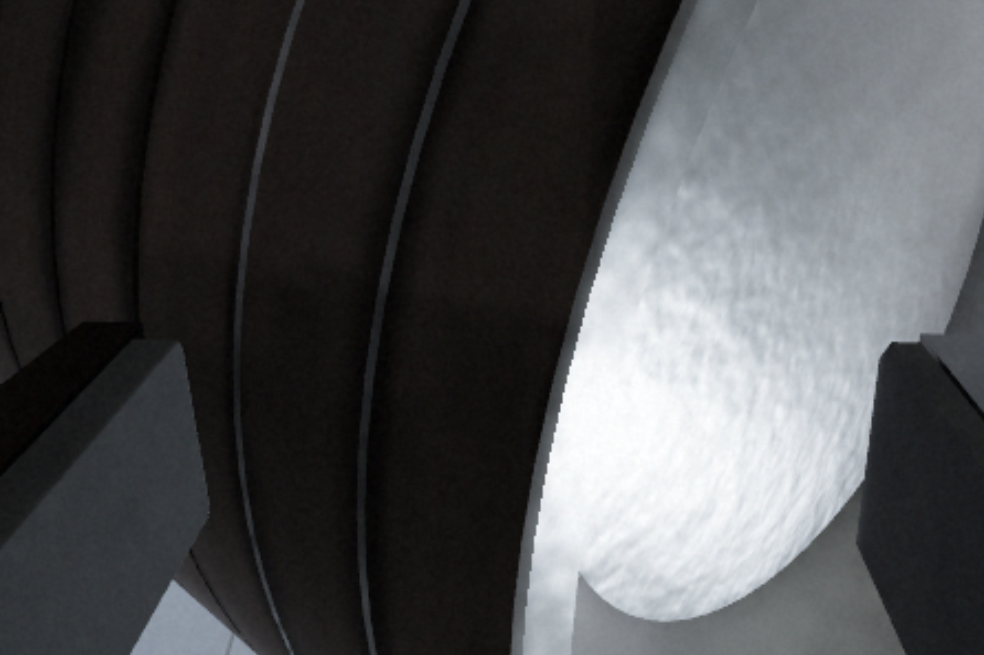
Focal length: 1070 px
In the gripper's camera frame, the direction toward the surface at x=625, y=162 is up.
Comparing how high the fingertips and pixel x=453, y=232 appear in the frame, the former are lower.
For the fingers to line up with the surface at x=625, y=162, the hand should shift 0.3 inches right.
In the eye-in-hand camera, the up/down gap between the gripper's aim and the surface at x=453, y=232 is 0.3 inches up.
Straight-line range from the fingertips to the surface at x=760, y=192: 4.5 inches.
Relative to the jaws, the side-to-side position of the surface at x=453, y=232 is 0.3 inches left.
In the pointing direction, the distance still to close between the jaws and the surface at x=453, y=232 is 1.1 inches.
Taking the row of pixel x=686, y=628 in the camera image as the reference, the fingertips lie above it.
